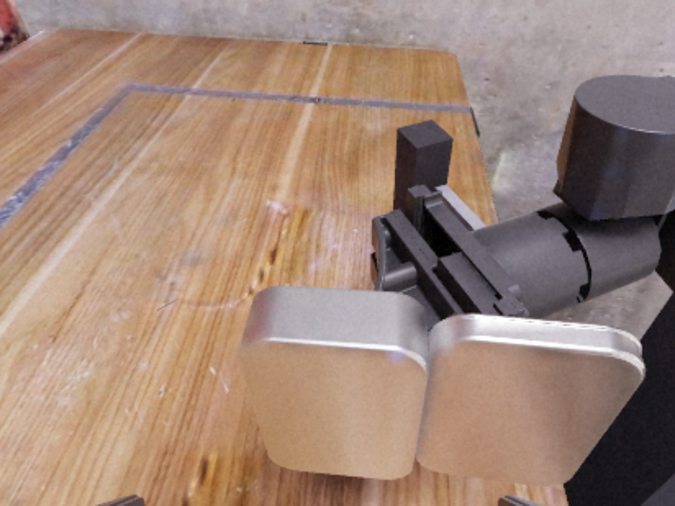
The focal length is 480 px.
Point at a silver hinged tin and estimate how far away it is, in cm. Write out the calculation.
Location: (318, 382)
Opposite edges: (242, 371), (622, 409)
Span in the image = sqrt((622 - 242)^2 + (409 - 371)^2) = 382 px
Real span ≈ 11.4 cm
Distance = focal length * real span / span in the image = 480 * 11.4 / 382 = 14.3 cm
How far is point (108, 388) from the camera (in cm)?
32.5
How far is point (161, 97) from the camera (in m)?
0.672
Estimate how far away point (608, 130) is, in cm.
21.0
